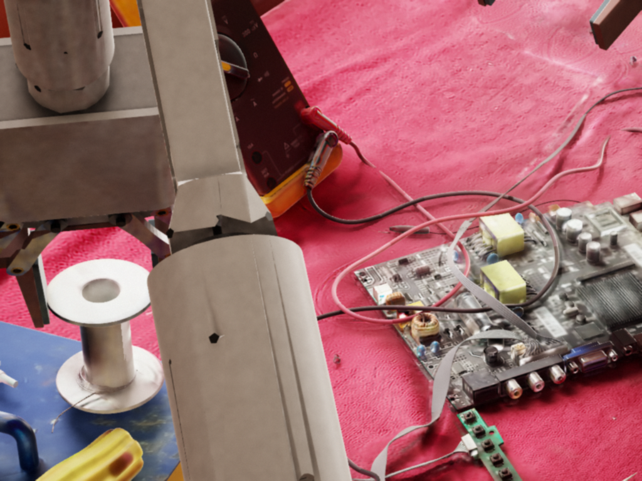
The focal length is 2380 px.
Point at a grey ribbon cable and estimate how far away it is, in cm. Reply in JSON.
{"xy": [444, 377], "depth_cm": 136.5}
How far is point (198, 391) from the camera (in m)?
0.758
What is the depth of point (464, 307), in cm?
140.8
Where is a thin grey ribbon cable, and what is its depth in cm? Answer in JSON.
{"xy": [521, 325], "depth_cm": 138.6}
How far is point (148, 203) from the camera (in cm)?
102.3
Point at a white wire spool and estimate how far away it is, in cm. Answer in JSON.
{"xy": [118, 294], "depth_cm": 113.8}
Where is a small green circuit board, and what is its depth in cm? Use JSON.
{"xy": [480, 434], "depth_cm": 133.0}
